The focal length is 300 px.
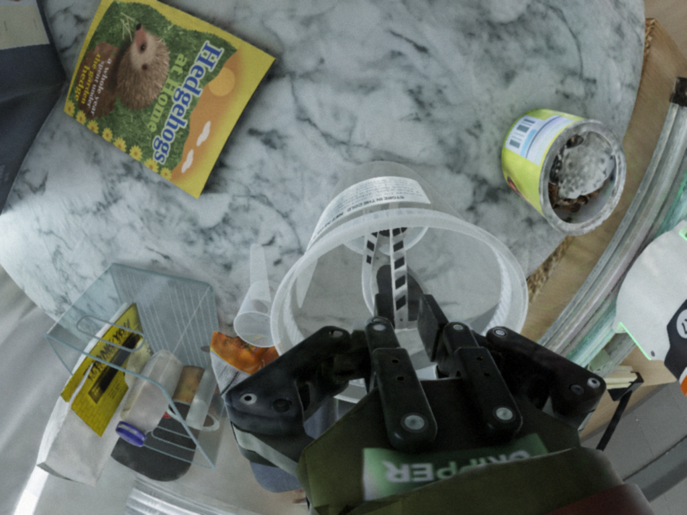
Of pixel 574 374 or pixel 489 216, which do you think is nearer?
pixel 574 374

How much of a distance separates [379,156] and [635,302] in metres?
0.35

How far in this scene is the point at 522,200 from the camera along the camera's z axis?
22.8cm

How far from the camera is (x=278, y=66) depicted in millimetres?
180

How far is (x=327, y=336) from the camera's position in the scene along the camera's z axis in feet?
0.37

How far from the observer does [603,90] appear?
16.3 cm

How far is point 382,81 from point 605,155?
0.571 ft

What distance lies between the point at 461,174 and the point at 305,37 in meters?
0.16

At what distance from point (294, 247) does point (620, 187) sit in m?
0.28

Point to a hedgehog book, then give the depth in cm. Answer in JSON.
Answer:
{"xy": [126, 78], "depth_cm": 16.8}

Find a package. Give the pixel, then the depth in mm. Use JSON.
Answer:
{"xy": [98, 384], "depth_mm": 240}

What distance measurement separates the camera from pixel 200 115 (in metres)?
0.19

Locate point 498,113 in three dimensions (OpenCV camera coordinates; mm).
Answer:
(120, -111, 191)

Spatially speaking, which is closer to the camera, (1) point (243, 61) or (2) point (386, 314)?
(2) point (386, 314)

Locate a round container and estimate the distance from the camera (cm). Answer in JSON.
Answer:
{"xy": [604, 153], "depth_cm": 14.9}

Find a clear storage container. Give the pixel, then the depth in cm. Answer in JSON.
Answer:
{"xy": [178, 335], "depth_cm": 22.3}

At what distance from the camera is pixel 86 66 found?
0.15 metres

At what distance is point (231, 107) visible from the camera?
189 mm

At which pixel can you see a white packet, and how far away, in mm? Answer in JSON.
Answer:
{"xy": [69, 449], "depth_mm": 180}

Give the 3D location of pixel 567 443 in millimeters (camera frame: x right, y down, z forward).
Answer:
(63, 52, 56)

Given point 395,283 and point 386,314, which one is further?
point 395,283

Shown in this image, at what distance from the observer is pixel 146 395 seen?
281 mm
